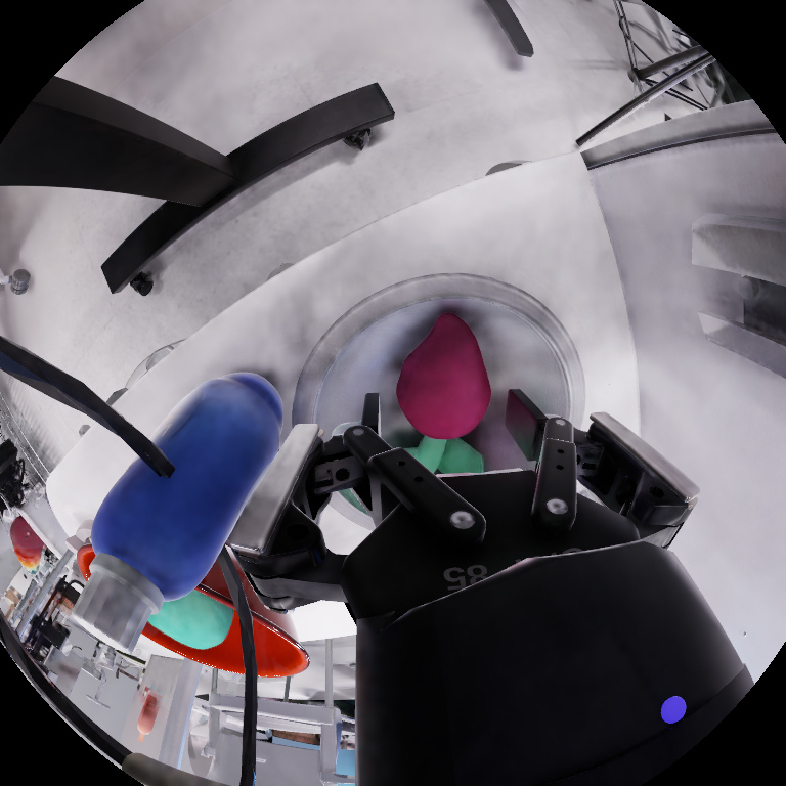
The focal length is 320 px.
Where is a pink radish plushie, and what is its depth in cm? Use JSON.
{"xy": [446, 389], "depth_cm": 16.8}
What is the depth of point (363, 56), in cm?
35.2
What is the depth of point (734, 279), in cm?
6.2
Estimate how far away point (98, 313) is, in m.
0.51
